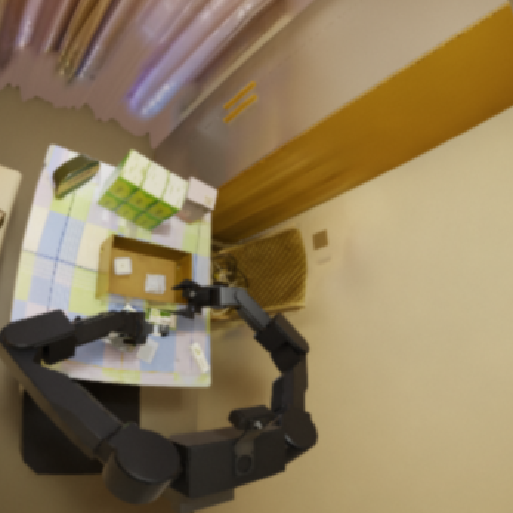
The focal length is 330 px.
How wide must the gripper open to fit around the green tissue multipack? 0.28 m
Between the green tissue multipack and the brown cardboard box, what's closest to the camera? the green tissue multipack
